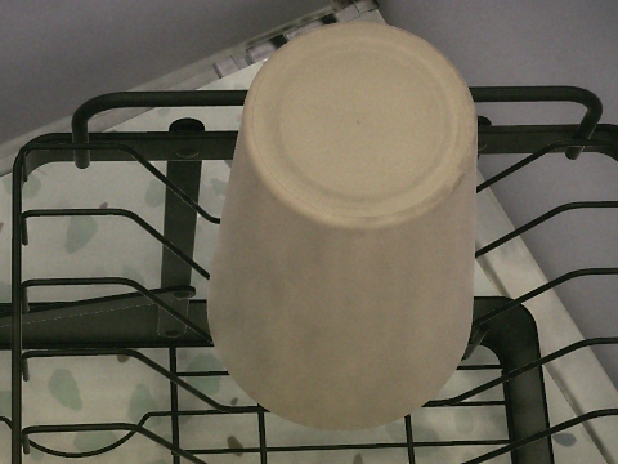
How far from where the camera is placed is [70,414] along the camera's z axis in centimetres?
72.8

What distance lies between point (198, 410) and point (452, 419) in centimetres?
12.2

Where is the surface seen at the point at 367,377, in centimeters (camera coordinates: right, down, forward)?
(1.7, 4.3, 48.2)

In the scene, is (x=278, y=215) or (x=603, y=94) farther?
(x=603, y=94)

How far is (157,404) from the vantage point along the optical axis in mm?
735

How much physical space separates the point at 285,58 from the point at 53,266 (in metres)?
0.355

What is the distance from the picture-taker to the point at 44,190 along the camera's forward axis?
770mm

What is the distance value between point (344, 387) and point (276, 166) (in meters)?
0.100

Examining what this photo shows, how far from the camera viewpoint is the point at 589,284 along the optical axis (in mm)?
771

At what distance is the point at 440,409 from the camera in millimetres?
750

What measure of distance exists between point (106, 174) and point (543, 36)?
21.8 cm

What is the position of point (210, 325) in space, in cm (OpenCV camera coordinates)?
(-3.2, 3.0, 52.5)

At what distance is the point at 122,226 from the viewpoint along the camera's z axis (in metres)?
0.768

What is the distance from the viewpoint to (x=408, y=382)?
0.496 m

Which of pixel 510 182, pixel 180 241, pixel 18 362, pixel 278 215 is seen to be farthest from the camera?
pixel 510 182

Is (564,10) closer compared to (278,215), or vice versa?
(278,215)

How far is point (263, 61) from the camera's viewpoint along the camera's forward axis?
0.812m
